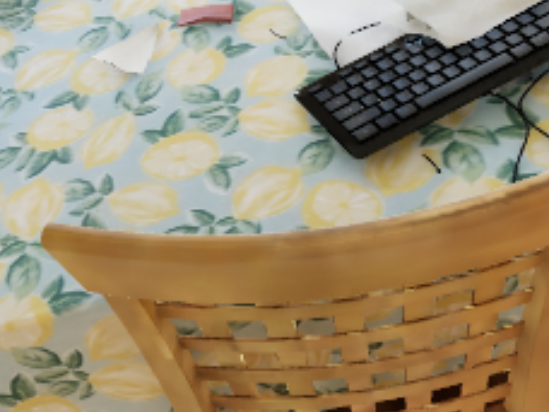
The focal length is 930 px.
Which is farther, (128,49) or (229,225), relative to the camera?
(128,49)

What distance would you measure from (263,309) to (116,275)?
0.437 feet

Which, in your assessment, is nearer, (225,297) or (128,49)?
(225,297)

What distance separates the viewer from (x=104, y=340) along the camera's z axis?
3.020 ft

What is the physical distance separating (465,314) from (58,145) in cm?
50.7

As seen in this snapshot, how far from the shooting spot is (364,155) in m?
0.939

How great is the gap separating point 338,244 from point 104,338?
14.71 inches

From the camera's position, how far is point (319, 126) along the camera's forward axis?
1011 millimetres

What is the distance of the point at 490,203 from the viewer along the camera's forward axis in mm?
631

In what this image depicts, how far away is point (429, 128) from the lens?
98.3 centimetres

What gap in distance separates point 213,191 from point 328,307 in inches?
10.02

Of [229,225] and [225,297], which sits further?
[229,225]

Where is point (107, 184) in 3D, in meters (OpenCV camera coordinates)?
(-0.182, -0.024, 0.999)

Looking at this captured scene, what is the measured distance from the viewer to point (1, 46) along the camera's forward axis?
1224 mm

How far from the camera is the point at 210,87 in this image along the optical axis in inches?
42.83

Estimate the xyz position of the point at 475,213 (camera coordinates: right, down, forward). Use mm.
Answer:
(132, 5, 629)

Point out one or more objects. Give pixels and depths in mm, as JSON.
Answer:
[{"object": "black computer keyboard", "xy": [475, 68], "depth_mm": 985}, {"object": "chair", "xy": [502, 227], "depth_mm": 649}]

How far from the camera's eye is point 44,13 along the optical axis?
4.148 feet
